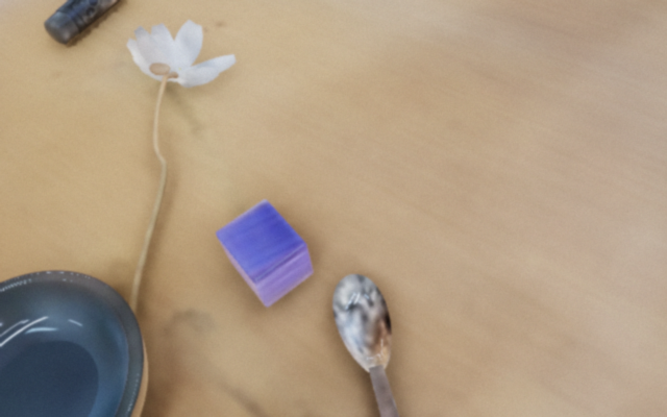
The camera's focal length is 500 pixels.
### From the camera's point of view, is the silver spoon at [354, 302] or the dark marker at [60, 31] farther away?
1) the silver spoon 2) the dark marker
2

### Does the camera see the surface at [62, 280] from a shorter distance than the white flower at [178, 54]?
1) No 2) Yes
2

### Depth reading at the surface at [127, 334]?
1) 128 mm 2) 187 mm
2

